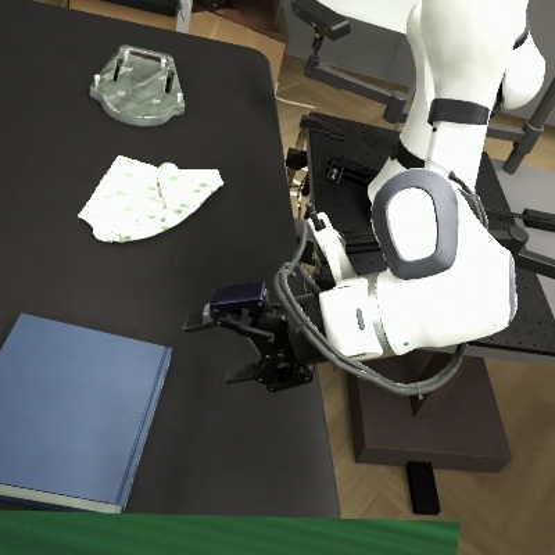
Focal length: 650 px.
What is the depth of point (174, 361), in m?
0.944
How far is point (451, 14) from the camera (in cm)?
63.2
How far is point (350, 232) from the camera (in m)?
1.205
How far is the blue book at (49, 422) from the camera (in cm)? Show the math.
True span ≈ 23.7 cm
Edge pixels: (30, 504), (72, 324)
Span in pixels = √((72 - 30)² + (504 - 324)²) = 185 px
Distance = focal length · true span / span in pixels = 650 · 23.7 / 185 = 83.3 cm
